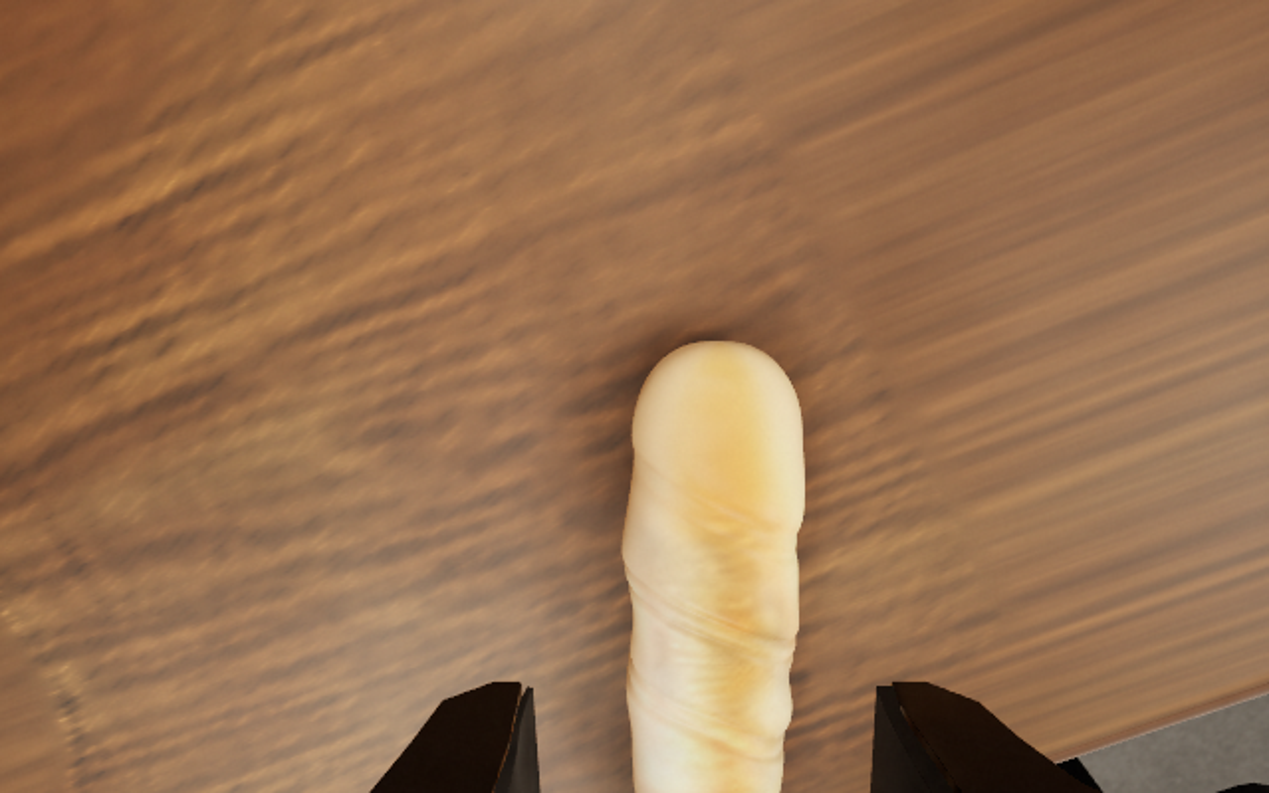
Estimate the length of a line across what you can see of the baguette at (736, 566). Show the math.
Physical size ~ 3.1 cm
Endpoints: (625, 566), (799, 566)
Size in pixels = 799 - 625 = 174 px
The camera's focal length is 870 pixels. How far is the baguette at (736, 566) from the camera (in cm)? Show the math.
Distance = focal length * physical size / size in pixels = 870 * 3.1 / 174 = 15.5 cm
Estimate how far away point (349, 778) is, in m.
0.190
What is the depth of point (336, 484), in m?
0.173
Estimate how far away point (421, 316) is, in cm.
16.4
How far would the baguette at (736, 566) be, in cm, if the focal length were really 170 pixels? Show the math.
Distance = focal length * physical size / size in pixels = 170 * 3.1 / 174 = 3.0 cm
